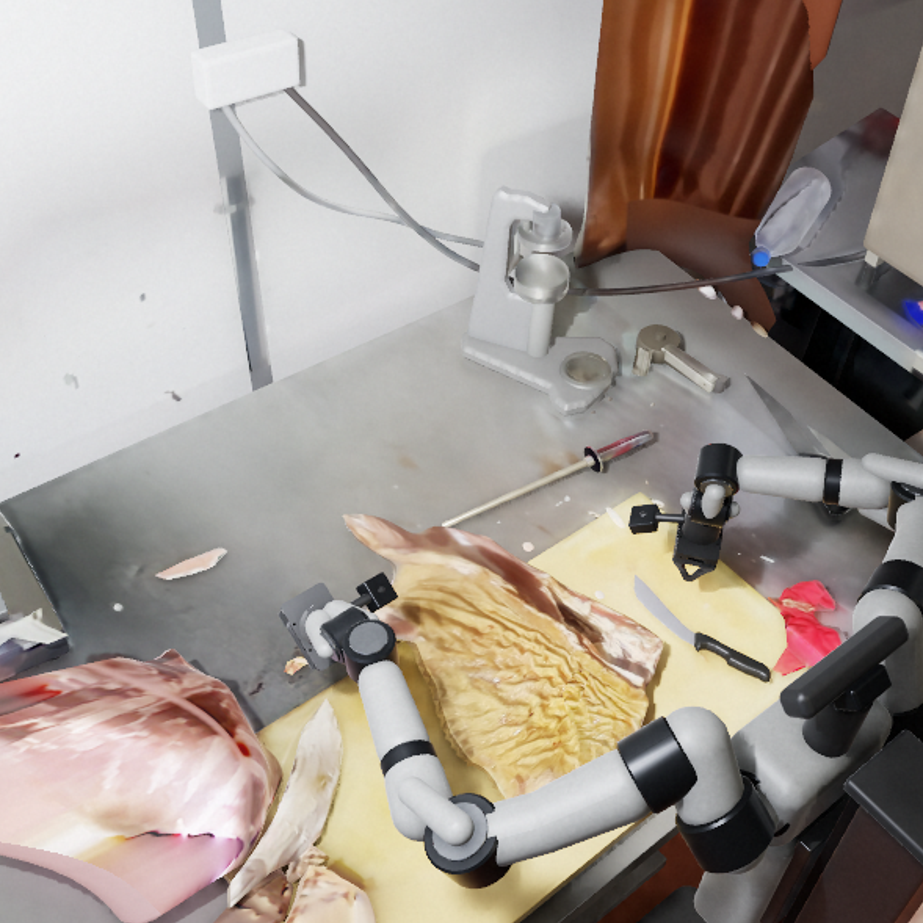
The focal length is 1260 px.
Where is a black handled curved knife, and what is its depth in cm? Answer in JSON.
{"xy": [740, 665], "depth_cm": 193.7}
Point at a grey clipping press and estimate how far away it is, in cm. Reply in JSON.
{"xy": [528, 307], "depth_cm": 230.3}
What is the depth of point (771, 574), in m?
2.130
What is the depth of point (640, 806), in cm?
133.3
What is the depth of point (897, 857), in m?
1.359
